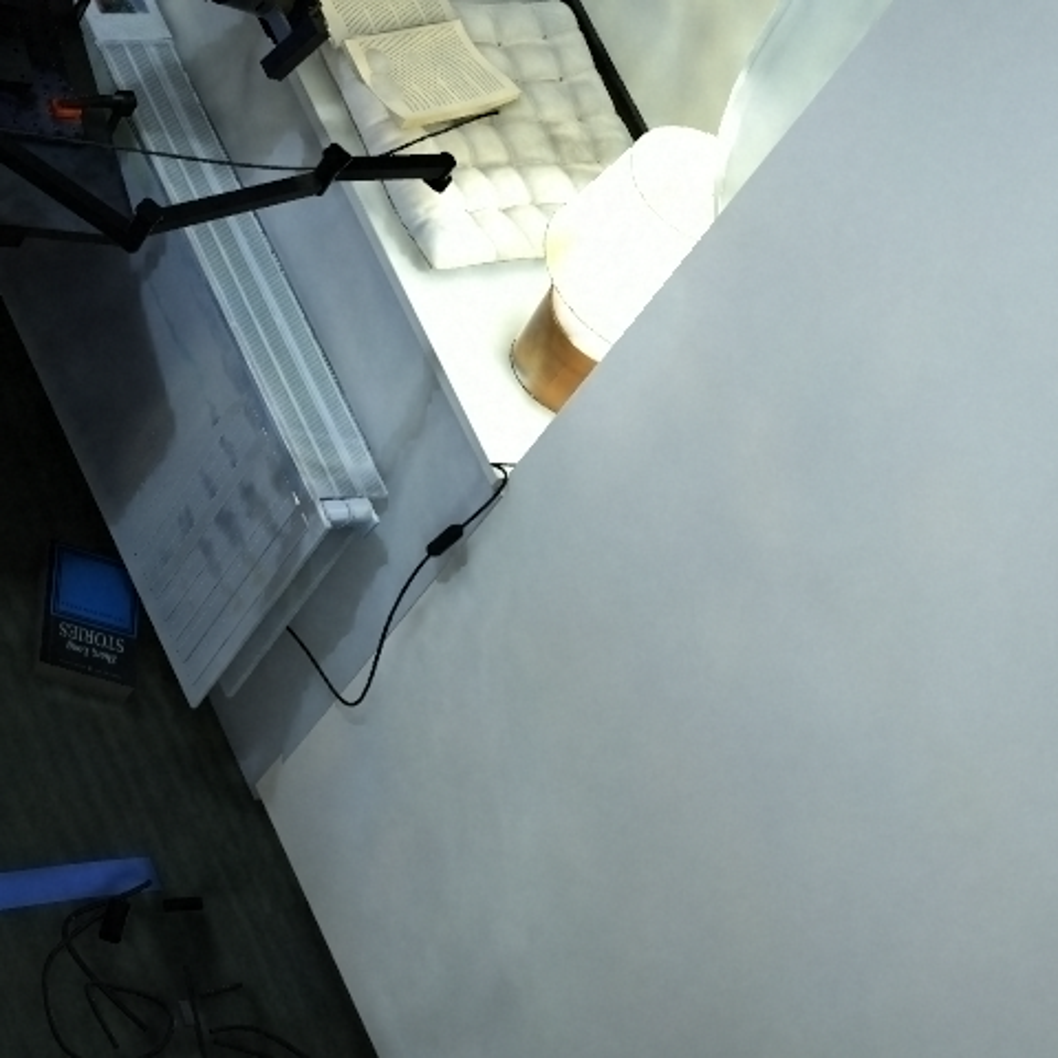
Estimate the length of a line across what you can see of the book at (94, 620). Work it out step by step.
Actual size ≈ 14.0 cm
Endpoints: (35, 615), (138, 625)
Size in pixels = √((138 − 35)² + (625 − 615)²) = 103 px
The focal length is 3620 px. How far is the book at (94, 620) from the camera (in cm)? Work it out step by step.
Distance = focal length × actual size ÷ size in pixels = 3620 × 14.0 ÷ 103 = 492.0 cm
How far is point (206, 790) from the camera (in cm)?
484.2
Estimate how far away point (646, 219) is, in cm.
425.2
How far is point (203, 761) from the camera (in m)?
4.87
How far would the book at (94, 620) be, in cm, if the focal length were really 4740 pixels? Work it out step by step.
Distance = focal length × actual size ÷ size in pixels = 4740 × 14.0 ÷ 103 = 644.3 cm
